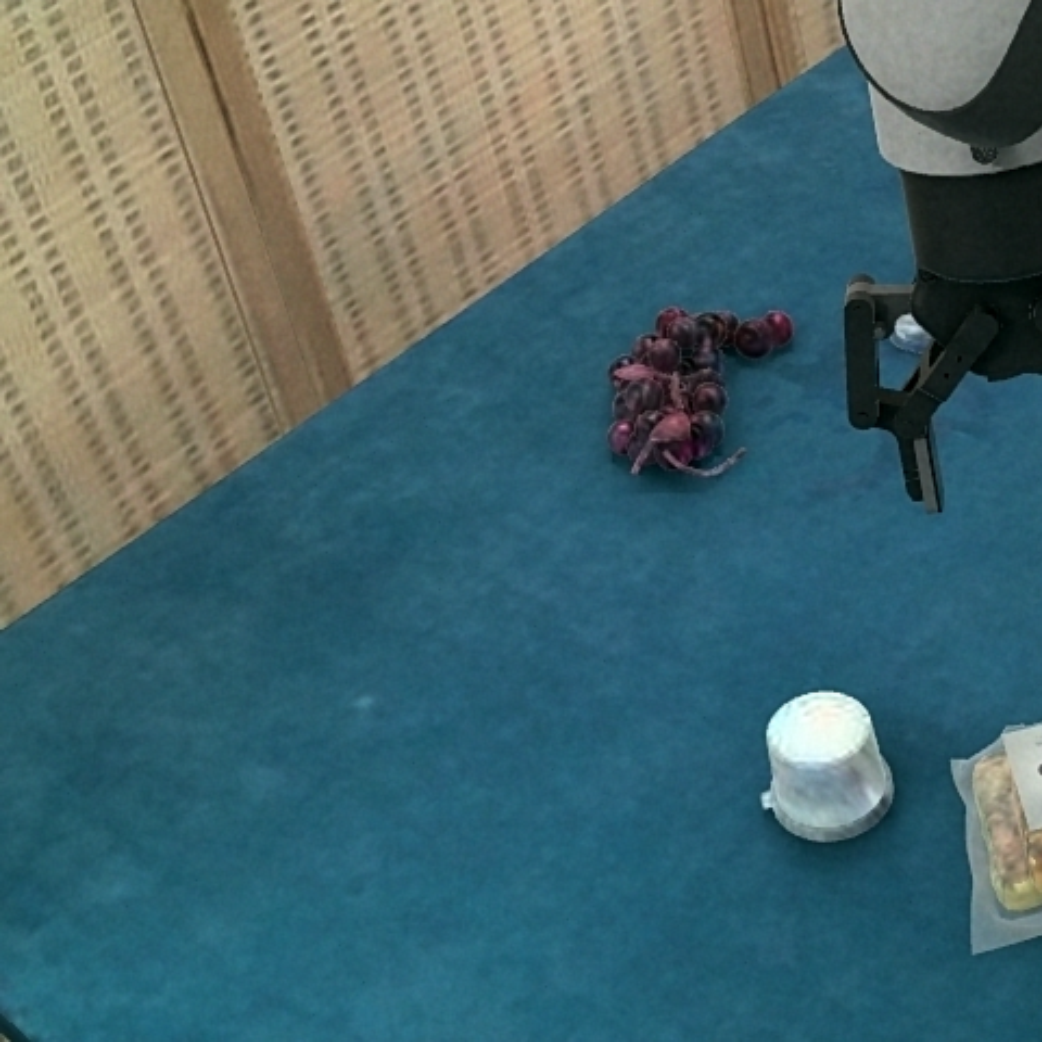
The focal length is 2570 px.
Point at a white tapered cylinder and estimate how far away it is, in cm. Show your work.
Position in the image: (808, 773)
Opposite edges: (808, 694), (840, 824)
Apparent size = sqrt((840 - 808)**2 + (824 - 694)**2) = 134 px
Actual size ~ 6.1 cm
Depth = focal length * actual size / apparent size = 2570 * 6.1 / 134 = 117.0 cm
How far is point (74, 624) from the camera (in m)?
1.377
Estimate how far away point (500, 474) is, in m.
1.406
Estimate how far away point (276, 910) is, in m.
1.194
